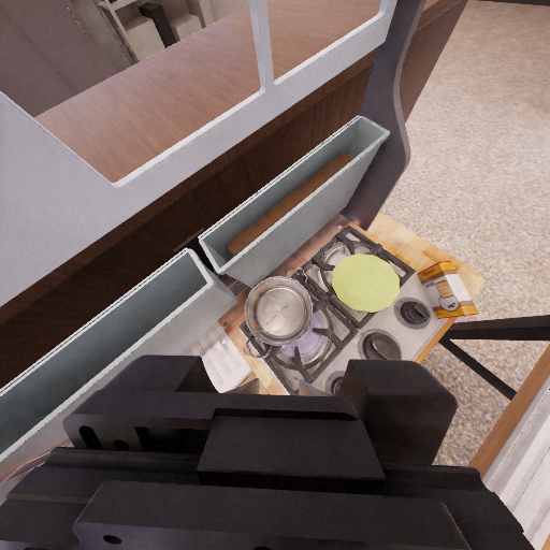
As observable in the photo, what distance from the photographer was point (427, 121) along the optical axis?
1.161 m

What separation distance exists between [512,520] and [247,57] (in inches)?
23.20

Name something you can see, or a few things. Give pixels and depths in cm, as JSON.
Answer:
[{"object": "silver metal pot", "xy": [274, 304], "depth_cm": 26.3}, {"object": "green plate", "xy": [374, 286], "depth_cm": 25.0}, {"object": "stove knob", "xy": [411, 317], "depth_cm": 23.8}]

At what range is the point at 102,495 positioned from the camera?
0.022 meters

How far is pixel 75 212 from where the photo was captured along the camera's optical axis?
90 millimetres

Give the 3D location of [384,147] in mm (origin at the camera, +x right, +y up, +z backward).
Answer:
(140, 163, -207)

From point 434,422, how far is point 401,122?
0.273m

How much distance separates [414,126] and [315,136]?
1429 mm

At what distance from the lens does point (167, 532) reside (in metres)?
0.020

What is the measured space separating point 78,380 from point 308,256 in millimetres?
350

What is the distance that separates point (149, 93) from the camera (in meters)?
0.333

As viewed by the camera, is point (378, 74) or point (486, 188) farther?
point (486, 188)

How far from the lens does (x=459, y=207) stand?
2.933 ft

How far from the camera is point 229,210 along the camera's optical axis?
1.116 feet

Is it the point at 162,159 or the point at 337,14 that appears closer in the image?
the point at 162,159

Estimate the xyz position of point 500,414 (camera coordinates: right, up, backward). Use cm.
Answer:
(81.8, -50.6, -58.7)

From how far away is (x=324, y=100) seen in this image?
0.317 m

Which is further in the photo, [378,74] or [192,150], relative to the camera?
[378,74]
